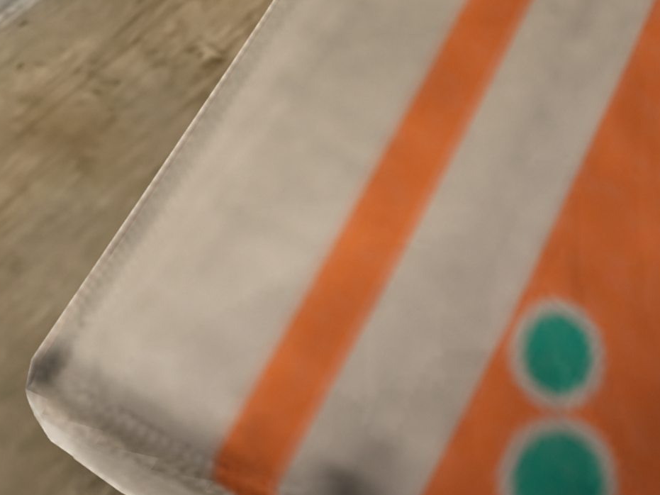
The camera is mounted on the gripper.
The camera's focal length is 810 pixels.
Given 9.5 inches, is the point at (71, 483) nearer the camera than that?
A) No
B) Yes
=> B
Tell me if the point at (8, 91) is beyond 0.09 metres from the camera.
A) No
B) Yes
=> B
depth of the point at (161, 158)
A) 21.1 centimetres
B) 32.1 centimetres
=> A
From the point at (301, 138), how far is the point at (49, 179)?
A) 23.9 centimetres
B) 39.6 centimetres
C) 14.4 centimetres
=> C
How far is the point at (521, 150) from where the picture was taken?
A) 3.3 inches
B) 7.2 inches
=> A
